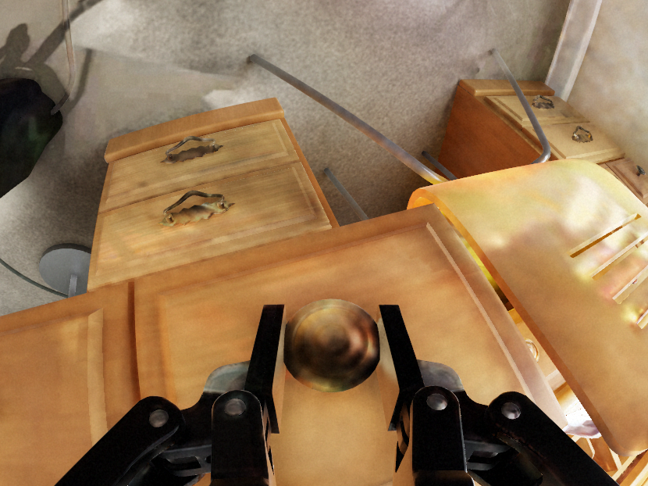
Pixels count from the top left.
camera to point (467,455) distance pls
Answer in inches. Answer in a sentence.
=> Its depth is about 2.6 inches.
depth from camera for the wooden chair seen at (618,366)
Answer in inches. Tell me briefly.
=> 7.2 inches or so.
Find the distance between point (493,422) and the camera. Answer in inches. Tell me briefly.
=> Somewhere near 2.5 inches.
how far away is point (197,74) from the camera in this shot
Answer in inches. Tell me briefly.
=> Close to 22.0 inches.
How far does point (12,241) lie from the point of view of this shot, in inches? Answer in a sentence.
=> The camera is 24.9 inches from point (12,241).
